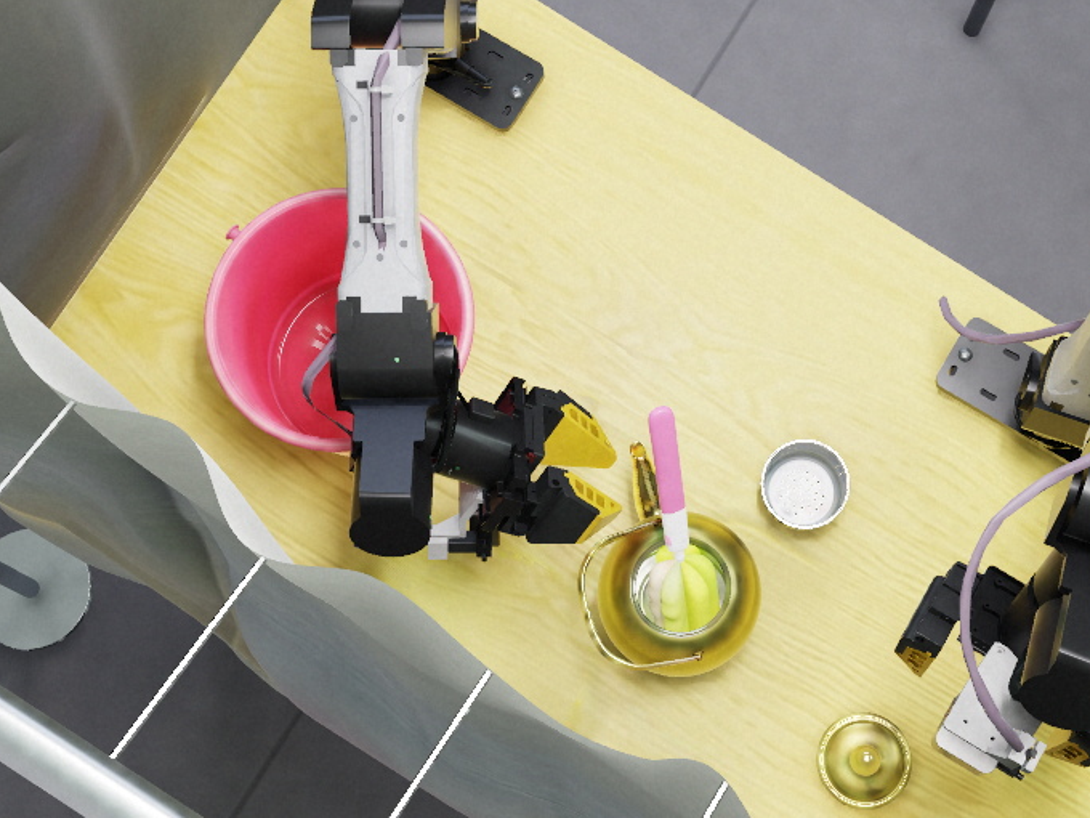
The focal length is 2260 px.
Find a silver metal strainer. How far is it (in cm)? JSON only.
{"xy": [797, 459], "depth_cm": 189.4}
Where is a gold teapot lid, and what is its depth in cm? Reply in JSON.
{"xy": [864, 769], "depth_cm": 180.0}
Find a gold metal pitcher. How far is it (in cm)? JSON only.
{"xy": [731, 627], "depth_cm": 177.8}
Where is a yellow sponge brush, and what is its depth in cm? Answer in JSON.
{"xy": [682, 597], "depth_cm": 178.2}
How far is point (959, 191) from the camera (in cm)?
272.6
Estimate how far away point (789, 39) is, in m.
2.78
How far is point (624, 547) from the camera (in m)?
1.80
